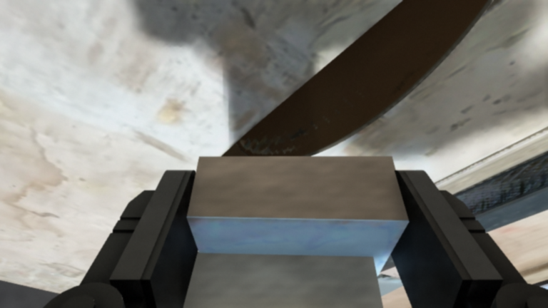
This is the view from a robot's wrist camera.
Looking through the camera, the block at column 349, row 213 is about 3.2 inches away.
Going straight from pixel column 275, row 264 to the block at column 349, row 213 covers 1.0 inches.
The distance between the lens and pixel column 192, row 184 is 3.4 inches.
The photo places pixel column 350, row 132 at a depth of 8.2 inches.
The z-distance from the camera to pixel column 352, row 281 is 3.5 inches.
